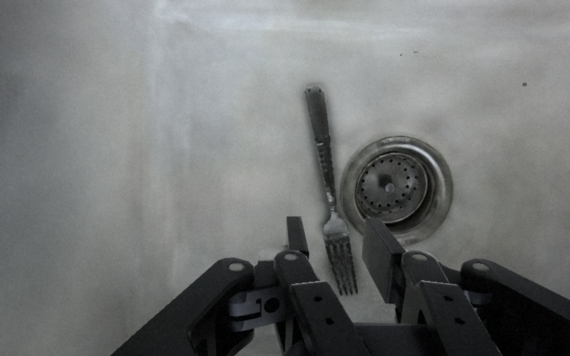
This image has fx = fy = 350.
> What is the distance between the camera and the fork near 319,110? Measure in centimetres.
34.0 cm
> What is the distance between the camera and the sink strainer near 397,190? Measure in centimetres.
39.5 cm
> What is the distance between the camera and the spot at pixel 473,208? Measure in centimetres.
35.6 cm
